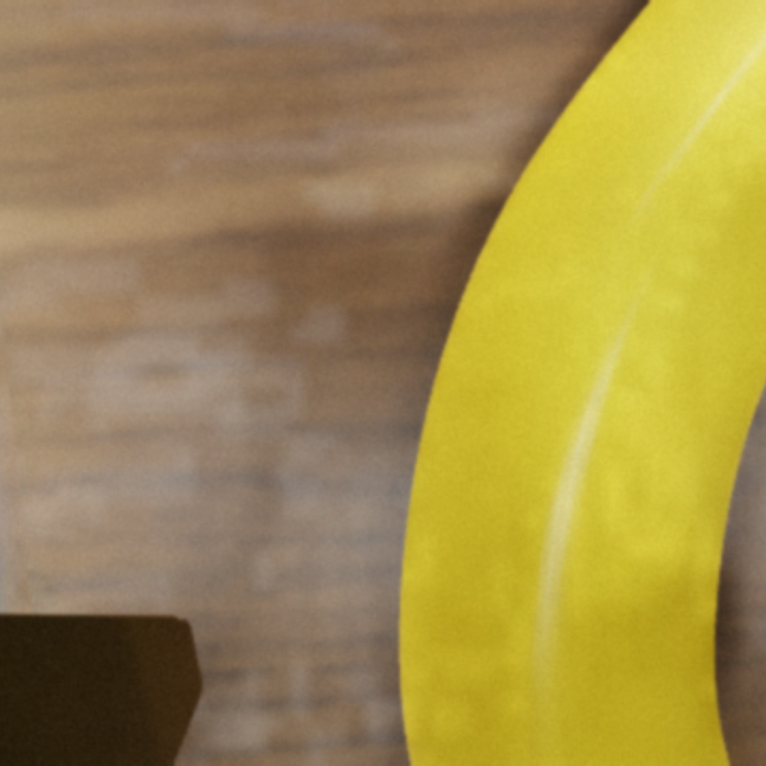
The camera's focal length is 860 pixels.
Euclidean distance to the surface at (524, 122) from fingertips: 7.3 cm
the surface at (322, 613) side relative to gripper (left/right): left
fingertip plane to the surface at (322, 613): 1.6 cm
